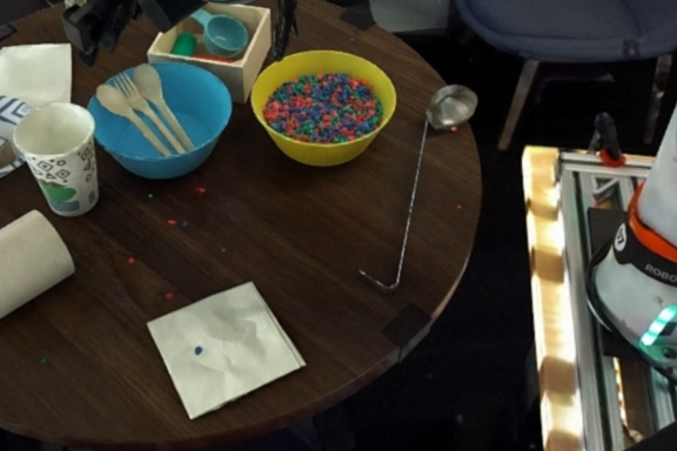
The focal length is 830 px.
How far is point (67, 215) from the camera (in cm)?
97.7
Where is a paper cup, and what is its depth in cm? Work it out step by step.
Pixel: (65, 189)
Edge pixels: (52, 103), (58, 213)
Apparent size = √((58 - 52)² + (213 - 103)²) = 110 px
Actual size ≈ 12.9 cm
Distance from the camera = focal length × actual size / apparent size = 830 × 12.9 / 110 = 97.3 cm
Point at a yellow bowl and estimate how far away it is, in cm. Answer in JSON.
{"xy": [275, 75], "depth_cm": 105.6}
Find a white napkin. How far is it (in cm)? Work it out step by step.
Pixel: (228, 342)
Edge pixels: (169, 371), (278, 321)
Apparent size = √((278 - 169)² + (371 - 321)²) = 120 px
Actual size ≈ 12.1 cm
Distance from the camera = focal length × actual size / apparent size = 830 × 12.1 / 120 = 83.7 cm
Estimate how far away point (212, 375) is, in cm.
82.5
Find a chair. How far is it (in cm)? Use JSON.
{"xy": [561, 9], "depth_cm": 219.9}
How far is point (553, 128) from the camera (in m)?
2.519
